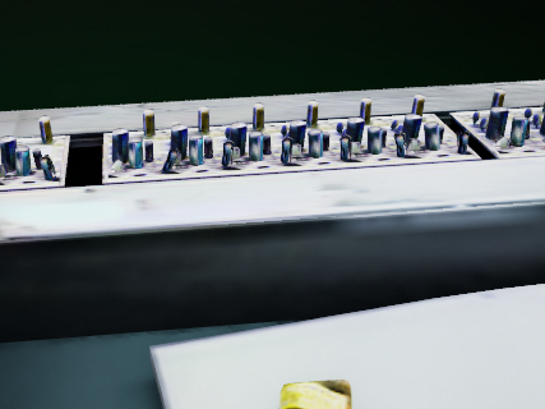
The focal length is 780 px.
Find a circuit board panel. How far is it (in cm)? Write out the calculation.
Location: (225, 151)
Endpoints: (103, 148), (446, 126)
Apparent size = √((446 − 103)² + (148 − 126)²) = 344 px
Physical size ≈ 19.9 cm
Depth = focal length × physical size ÷ apparent size = 780 × 19.9 ÷ 344 = 45.1 cm
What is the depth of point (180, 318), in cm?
40.0
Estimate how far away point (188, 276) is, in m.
0.391
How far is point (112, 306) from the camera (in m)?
0.394
